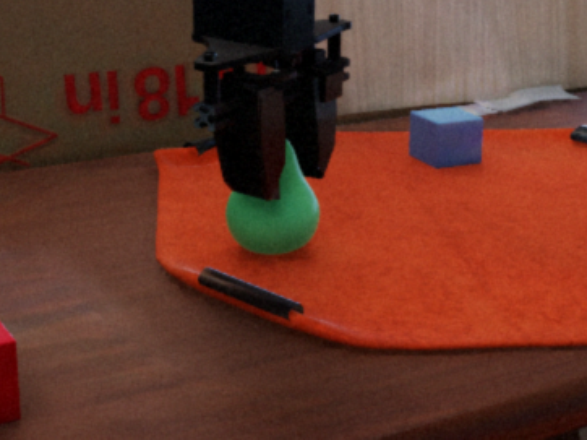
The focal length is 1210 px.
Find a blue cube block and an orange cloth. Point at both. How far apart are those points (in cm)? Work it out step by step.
Blue cube block: pixel (437, 138), depth ≈ 65.9 cm
Orange cloth: pixel (417, 228), depth ≈ 57.3 cm
Offset in the image plane ≈ 4.5 cm
Depth offset = 65.9 − 57.3 = 8.6 cm
Distance = √(offset in the image plane² + depth offset²) = √(4.5² + 8.6²) = 9.7 cm
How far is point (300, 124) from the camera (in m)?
0.532
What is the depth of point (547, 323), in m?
0.472
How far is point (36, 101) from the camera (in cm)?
65.8
